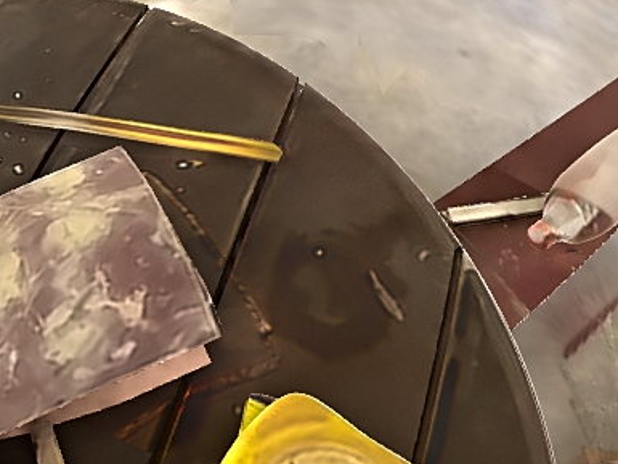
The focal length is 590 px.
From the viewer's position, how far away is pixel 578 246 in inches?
25.07

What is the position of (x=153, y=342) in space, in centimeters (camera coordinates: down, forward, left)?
(3.9, 20.1, 5.5)

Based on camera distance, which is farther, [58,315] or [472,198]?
[472,198]

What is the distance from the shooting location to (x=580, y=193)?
1.890 ft

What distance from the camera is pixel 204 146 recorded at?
28.8 centimetres

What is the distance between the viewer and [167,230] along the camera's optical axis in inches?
9.01

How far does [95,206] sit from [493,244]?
1.564ft

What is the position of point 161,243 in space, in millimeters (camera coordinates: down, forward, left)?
(4, 225, 57)

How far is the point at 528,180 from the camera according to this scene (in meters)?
0.672

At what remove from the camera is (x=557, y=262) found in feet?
2.036

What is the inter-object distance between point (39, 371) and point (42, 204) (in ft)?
0.264

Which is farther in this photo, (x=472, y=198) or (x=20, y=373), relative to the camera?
(x=472, y=198)

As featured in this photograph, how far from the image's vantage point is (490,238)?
2.038ft

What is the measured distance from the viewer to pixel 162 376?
8.92 inches

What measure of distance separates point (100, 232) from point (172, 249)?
33mm

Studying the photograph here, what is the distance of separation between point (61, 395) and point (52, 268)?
0.055 meters
